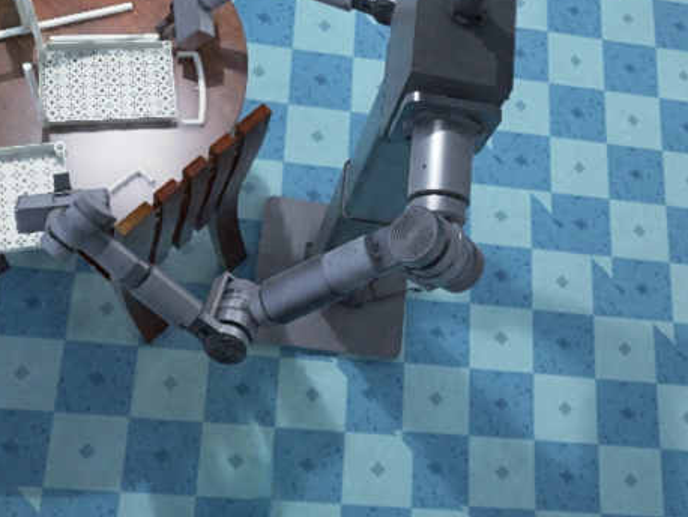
1. Would you say the wooden chair @ (x=215, y=196) lies more than 1.5 meters from where the camera is?
A. Yes
B. No
A
2. Would you say the surface at (x=80, y=221) lies more than 3 meters from where the camera is?
A. No
B. Yes
A
3. Would you say the surface at (x=292, y=292) lies more than 0.83 meters from where the camera is?
A. No
B. Yes
B
4. Would you say the surface at (x=8, y=42) lies more than 4.8 meters from where the camera is?
A. No
B. Yes
A
5. Would you say the surface at (x=215, y=101) lies more than 5 meters from where the camera is?
A. Yes
B. No
B
6. Would you say the surface at (x=165, y=120) lies more than 4.4 meters from where the camera is?
A. Yes
B. No
B
